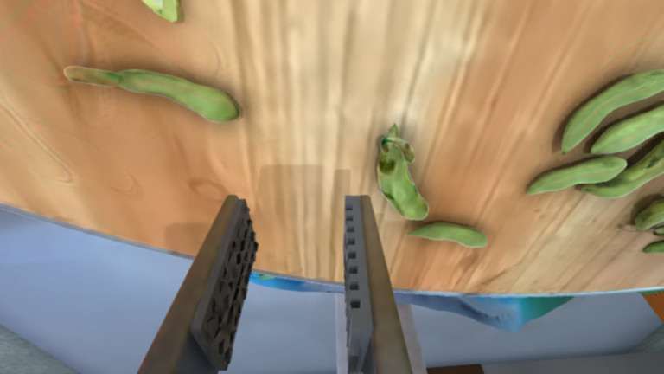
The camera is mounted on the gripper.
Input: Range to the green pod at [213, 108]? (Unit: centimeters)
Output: 10.9 centimeters
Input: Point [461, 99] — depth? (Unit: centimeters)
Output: 11.9 centimeters
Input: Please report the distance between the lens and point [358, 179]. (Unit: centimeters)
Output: 14.4 centimeters
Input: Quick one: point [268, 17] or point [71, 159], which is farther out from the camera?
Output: Point [71, 159]
